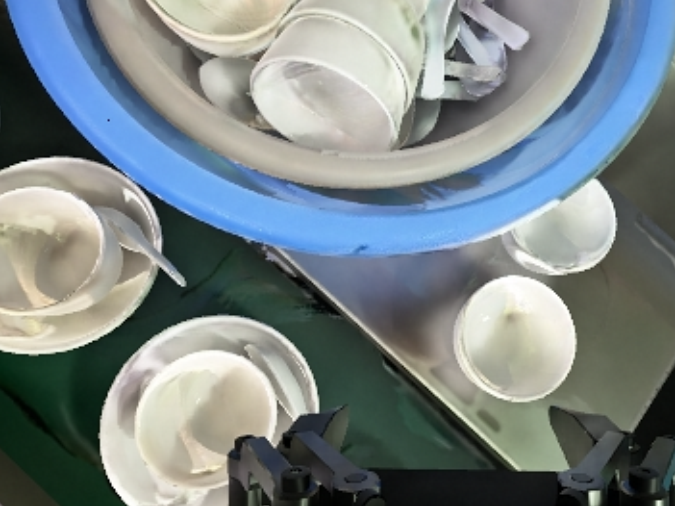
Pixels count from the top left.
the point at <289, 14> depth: 10.1 in
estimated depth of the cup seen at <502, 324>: 12.7 in
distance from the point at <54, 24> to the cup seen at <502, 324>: 11.3 in
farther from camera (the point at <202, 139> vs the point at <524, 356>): the point at <524, 356>
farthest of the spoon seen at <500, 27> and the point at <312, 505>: the spoon seen at <500, 27>
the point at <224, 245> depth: 14.9 in
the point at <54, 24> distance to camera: 10.1 in
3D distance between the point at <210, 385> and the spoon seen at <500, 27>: 11.7 in
